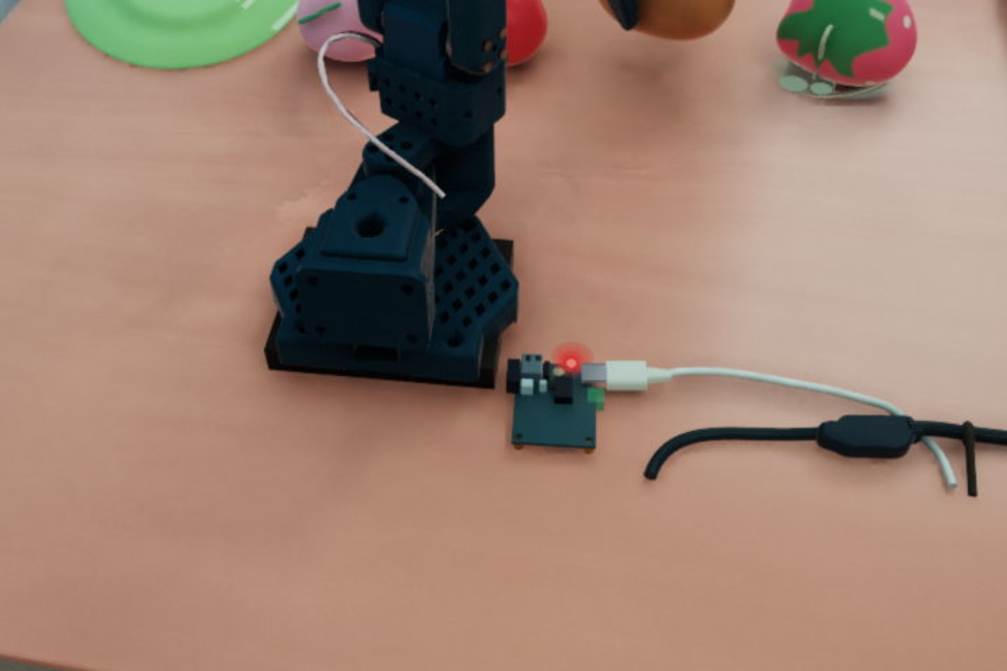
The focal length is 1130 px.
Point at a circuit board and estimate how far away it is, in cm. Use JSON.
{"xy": [543, 396], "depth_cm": 46.8}
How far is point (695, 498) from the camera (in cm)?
43.5
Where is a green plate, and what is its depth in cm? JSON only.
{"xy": [183, 10], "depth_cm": 69.0}
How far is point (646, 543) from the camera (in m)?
0.423
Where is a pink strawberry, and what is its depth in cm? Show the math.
Position in the image: (845, 10)
Edges: (782, 18), (914, 49)
Size in the image = √((914 - 782)² + (49 - 18)²) = 136 px
Real size ≈ 6.8 cm
Distance = focal length × real size / size in the image = 1130 × 6.8 / 136 = 56.5 cm
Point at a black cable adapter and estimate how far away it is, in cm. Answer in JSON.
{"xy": [863, 443], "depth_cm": 43.4}
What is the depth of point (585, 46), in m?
0.660
